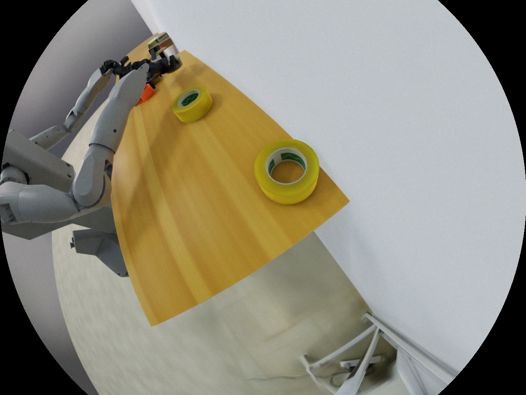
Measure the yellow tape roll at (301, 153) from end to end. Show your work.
Actual size ≈ 13.6 cm
Endpoints: (286, 138), (286, 203)
Size in the image = 203 − 138 = 65 px
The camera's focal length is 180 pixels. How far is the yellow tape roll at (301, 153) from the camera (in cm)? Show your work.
Distance = focal length × actual size ÷ size in the image = 180 × 13.6 ÷ 65 = 37.7 cm
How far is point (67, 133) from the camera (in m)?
0.59
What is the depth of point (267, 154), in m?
0.36
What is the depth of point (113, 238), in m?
0.81
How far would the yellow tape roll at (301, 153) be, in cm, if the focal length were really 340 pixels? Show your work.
Distance = focal length × actual size ÷ size in the image = 340 × 13.6 ÷ 65 = 71.1 cm
